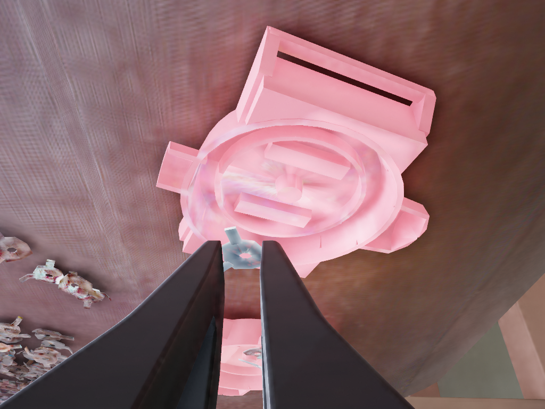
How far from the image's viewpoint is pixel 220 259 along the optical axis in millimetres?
87

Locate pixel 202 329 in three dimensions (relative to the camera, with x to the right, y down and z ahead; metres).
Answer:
(-0.010, 0.019, 0.067)

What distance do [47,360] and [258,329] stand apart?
0.083 meters

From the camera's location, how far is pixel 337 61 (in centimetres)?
7.9

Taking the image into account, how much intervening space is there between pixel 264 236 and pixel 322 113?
0.045 metres

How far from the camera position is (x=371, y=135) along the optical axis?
0.261 ft

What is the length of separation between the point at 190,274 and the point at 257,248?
0.067 ft

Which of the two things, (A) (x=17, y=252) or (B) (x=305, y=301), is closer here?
(B) (x=305, y=301)

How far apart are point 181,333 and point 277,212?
0.053 metres

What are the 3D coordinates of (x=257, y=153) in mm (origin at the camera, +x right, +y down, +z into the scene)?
(-3, -10, 92)

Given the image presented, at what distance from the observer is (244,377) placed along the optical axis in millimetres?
185

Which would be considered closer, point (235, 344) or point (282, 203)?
point (282, 203)

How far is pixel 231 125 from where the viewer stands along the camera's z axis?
3.24 inches

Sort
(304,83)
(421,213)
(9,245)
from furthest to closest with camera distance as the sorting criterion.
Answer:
1. (9,245)
2. (421,213)
3. (304,83)

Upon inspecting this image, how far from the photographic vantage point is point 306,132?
8.5cm

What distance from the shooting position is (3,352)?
0.580 feet

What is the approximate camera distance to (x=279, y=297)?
6.1cm
